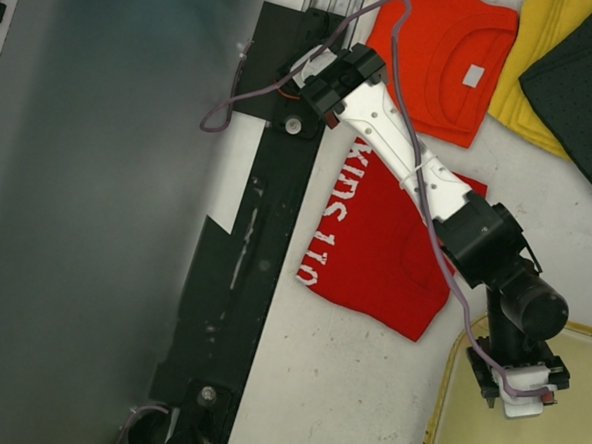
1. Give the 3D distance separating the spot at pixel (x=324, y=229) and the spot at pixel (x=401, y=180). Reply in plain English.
The distance from the spot at pixel (x=324, y=229) to the spot at pixel (x=401, y=180) is 0.45 m.
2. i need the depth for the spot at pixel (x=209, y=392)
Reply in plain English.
The photo places the spot at pixel (x=209, y=392) at a depth of 1.60 m.
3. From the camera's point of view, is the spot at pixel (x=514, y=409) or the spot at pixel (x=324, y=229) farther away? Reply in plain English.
Between the spot at pixel (x=324, y=229) and the spot at pixel (x=514, y=409), the more distant from the lens is the spot at pixel (x=324, y=229).
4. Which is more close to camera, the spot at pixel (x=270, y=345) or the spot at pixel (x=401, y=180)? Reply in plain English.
Looking at the spot at pixel (x=270, y=345) and the spot at pixel (x=401, y=180), the camera sits closer to the spot at pixel (x=401, y=180).
